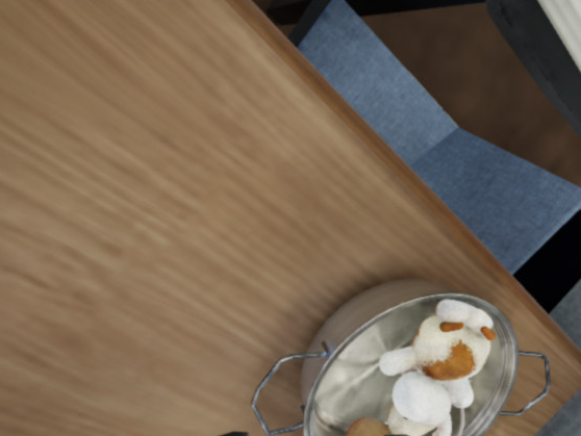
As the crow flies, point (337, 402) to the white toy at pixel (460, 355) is 0.064 meters.
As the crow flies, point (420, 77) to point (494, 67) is 0.170 meters.
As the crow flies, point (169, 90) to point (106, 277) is 0.069 meters.
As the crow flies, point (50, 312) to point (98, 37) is 0.094 meters.
